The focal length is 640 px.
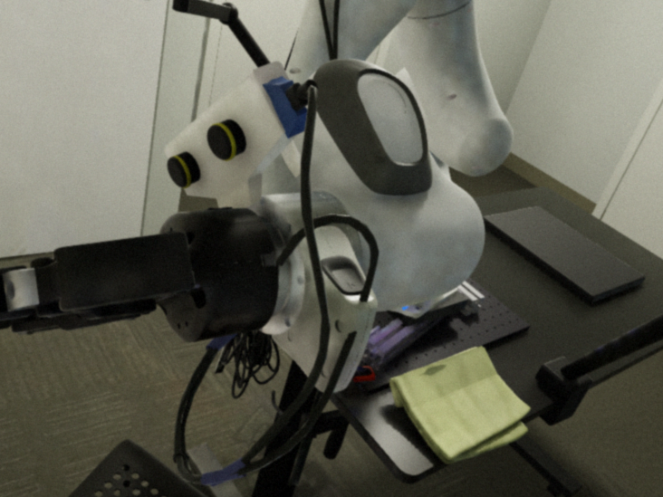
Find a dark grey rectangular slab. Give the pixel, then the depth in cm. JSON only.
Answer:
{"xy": [557, 240], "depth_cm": 166.0}

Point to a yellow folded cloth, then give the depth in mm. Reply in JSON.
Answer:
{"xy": [481, 416], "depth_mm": 1035}

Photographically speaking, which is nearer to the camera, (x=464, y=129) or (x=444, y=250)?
(x=444, y=250)

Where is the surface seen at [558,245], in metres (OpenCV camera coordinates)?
(0.566, -0.007, 1.634)

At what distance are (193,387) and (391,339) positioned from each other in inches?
24.57

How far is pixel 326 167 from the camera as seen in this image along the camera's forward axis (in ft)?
1.428

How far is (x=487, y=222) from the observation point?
5.414 feet

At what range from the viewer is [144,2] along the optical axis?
6.554 feet

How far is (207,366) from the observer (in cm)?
51.7

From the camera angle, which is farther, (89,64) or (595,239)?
(89,64)

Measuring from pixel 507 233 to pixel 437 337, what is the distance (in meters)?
0.529

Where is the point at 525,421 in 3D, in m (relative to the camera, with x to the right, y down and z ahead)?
(0.326, 0.290, 1.102)

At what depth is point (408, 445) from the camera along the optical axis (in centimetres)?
97.1

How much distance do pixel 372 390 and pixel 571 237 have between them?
0.904 metres

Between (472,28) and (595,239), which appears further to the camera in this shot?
(595,239)

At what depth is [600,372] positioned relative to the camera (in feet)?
4.143

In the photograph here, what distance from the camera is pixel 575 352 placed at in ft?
4.256

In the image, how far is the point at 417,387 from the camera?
1.024 metres

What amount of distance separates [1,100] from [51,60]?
195 millimetres
